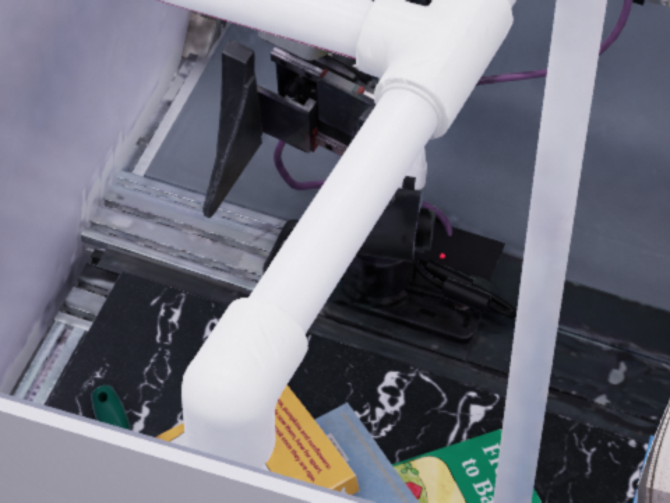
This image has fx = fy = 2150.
Q1. what depth is the white pipe stand at column 423, row 60 at
Measure in feet. Format: JSON
A1. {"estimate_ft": 2.8}

Q2. what depth is the surface at column 237, row 104 at
Measure in feet. Format: JSON
A2. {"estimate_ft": 4.8}

Q3. what depth is the surface at column 246, row 180 at
Measure in feet. Format: JSON
A3. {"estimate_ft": 6.6}

Q4. what depth is the surface at column 440, row 368 at
Measure in feet. Format: JSON
A4. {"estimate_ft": 6.2}

Q5. what depth is the surface at column 371, row 42 at
Measure in feet. Format: JSON
A5. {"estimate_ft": 2.9}

Q6. what depth is the surface at column 486, row 438 at
Measure in feet. Format: JSON
A6. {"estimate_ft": 6.0}

Q7. Estimate the distance from the camera to the surface at column 658, row 221. Measure in feet. Format: JSON
A7. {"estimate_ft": 6.6}

Q8. What depth would a depth sensor at the camera report for the surface at column 471, row 187 in feet? Format: JSON
A8. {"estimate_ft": 6.7}

